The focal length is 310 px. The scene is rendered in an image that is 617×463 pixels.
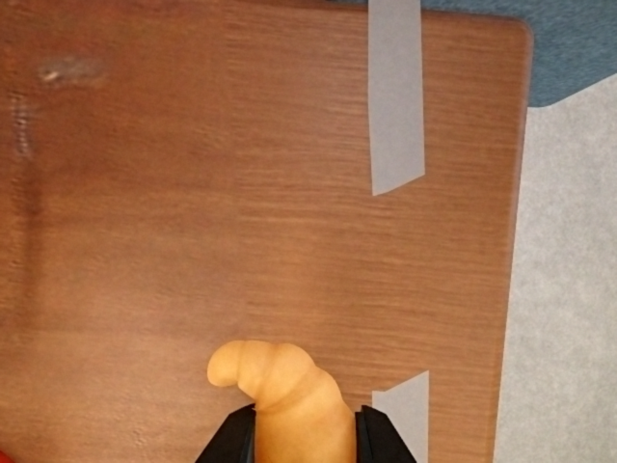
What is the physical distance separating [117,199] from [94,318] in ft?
0.215

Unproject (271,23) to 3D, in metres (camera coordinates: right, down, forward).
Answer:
(-0.020, -0.110, 0.165)

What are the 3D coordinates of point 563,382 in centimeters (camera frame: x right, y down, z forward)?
(70.2, 41.5, 86.0)

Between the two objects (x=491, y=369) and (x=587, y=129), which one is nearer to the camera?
(x=491, y=369)

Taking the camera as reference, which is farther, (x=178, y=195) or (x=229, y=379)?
(x=178, y=195)

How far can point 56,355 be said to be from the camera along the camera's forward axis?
168mm

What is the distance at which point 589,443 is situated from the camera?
2.833 feet

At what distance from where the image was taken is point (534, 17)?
17.0 centimetres

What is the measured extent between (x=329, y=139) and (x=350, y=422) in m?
0.129

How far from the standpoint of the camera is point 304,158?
16.7 centimetres

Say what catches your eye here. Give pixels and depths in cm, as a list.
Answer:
- orange toy croissant (272,375): 9.7 cm

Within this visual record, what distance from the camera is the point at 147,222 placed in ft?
0.548

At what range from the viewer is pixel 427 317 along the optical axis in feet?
0.553

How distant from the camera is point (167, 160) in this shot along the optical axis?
0.546ft

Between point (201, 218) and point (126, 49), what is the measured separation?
0.097 metres

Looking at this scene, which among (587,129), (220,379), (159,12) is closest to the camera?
(220,379)

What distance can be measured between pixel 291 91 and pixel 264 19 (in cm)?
4.0

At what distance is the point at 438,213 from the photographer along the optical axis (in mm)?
167
